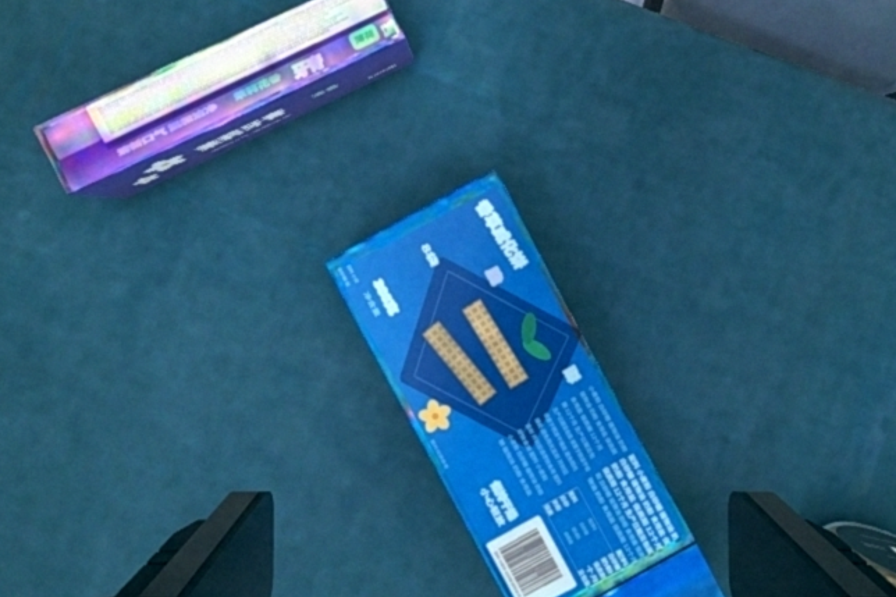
### The purple box at x=285, y=63, length end to end in centimeters? Answer in JSON.
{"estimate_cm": 18.6}

